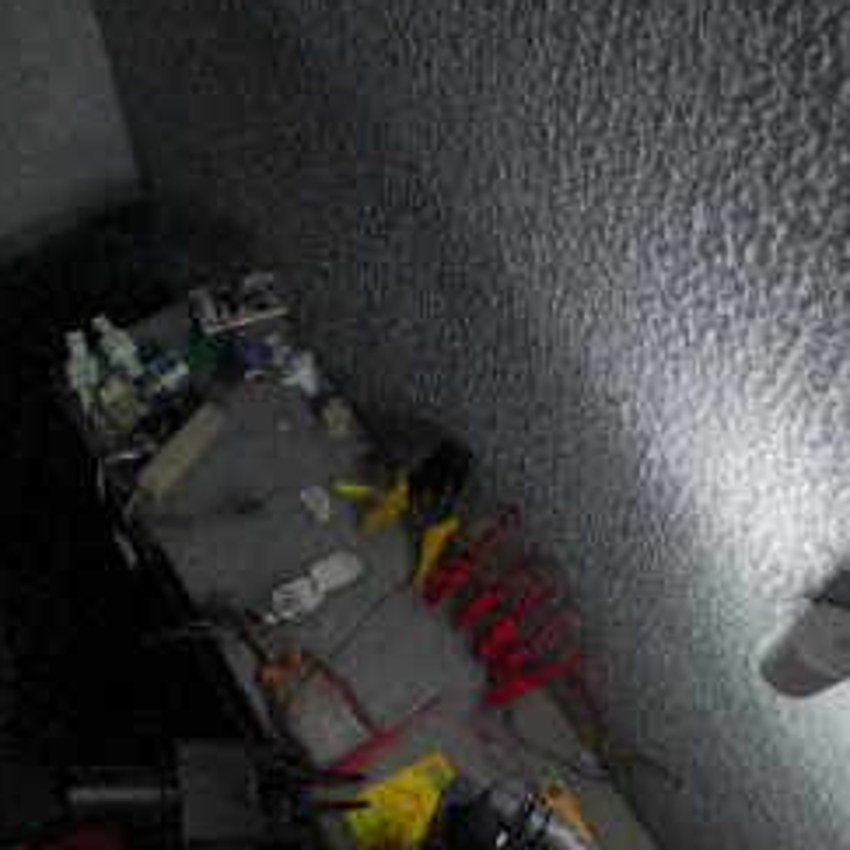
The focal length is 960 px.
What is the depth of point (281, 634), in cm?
114.3
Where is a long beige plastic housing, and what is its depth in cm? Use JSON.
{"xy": [187, 445], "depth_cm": 118.8}
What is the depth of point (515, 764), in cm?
107.6
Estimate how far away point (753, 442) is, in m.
0.595
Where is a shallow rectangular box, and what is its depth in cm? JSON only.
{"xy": [246, 302], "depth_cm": 132.0}
